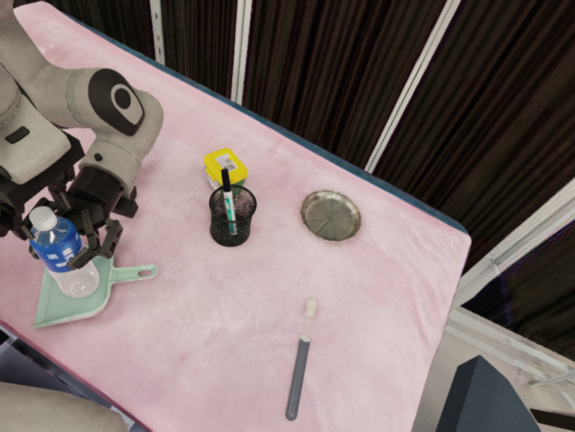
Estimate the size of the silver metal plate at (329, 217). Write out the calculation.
Real span ≈ 13.9 cm
Edges: (300, 216), (361, 216)
Apparent span = 361 − 300 = 61 px
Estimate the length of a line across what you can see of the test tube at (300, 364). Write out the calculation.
Real span ≈ 20.7 cm
Edges: (290, 420), (312, 300)
Apparent span = √((312 − 290)² + (420 − 300)²) = 122 px
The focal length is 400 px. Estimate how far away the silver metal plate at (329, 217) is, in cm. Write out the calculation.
Distance from the camera = focal length × real span / apparent span = 400 × 13.9 / 61 = 91.1 cm
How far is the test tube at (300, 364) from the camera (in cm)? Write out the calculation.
Distance from the camera = focal length × real span / apparent span = 400 × 20.7 / 122 = 67.9 cm
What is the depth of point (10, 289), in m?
0.69
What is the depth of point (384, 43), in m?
1.10
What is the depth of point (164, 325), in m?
0.70
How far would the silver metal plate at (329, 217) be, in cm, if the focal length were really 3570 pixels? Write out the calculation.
Distance from the camera = focal length × real span / apparent span = 3570 × 13.9 / 61 = 813.5 cm
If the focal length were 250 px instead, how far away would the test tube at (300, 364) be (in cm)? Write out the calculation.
Distance from the camera = focal length × real span / apparent span = 250 × 20.7 / 122 = 42.4 cm
